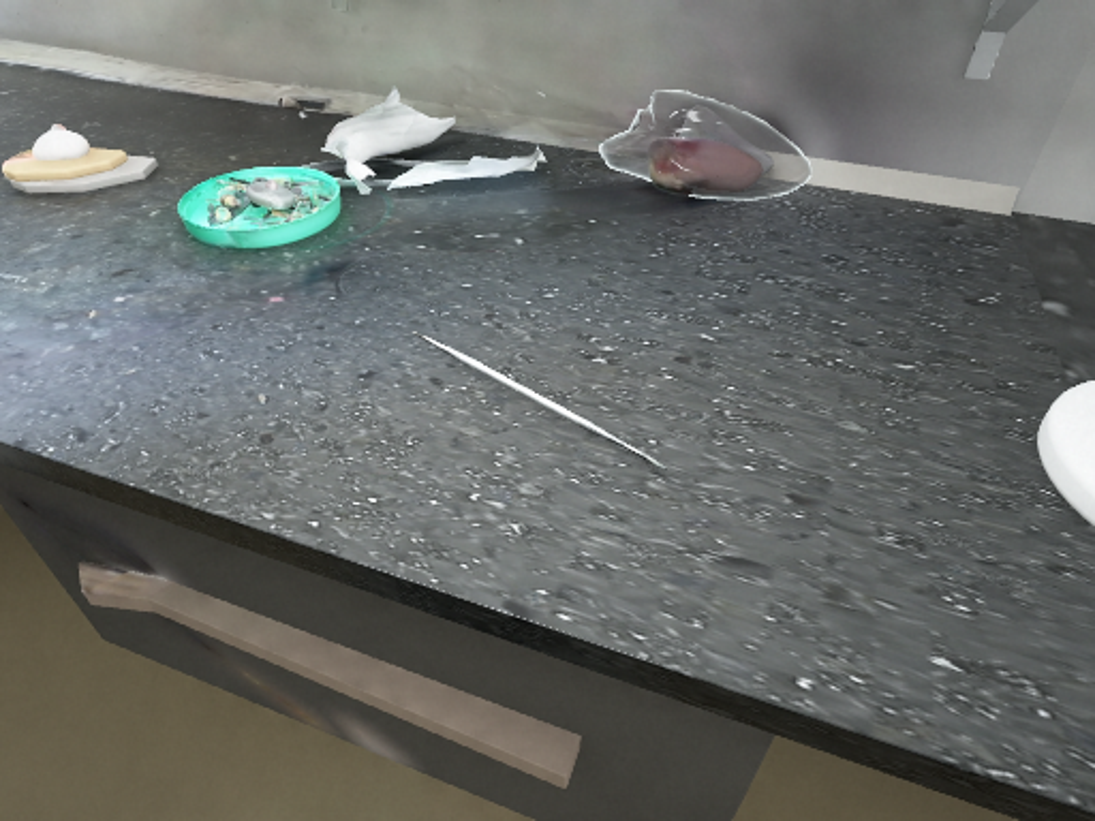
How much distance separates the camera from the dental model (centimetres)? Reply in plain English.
Roughly 55.3 cm.
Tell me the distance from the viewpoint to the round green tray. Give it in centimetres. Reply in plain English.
Approximately 49.3 cm.
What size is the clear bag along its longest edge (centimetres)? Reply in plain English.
14.4 cm.
